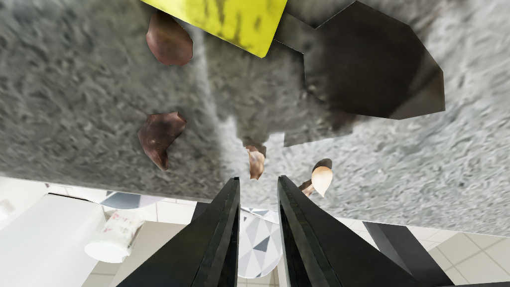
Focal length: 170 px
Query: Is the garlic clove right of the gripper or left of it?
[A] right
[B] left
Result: [A] right
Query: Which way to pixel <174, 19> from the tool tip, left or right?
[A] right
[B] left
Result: [B] left
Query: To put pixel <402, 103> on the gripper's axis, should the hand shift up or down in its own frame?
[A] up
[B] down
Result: [A] up
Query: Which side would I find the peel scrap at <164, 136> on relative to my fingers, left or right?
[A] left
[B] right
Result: [A] left
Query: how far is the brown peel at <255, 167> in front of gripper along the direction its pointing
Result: 2.4 centimetres
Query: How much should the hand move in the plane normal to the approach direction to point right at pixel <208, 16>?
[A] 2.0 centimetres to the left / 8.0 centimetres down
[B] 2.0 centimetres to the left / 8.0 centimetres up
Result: [B] 2.0 centimetres to the left / 8.0 centimetres up
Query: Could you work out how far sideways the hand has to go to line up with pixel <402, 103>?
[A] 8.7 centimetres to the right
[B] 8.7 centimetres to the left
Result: [A] 8.7 centimetres to the right
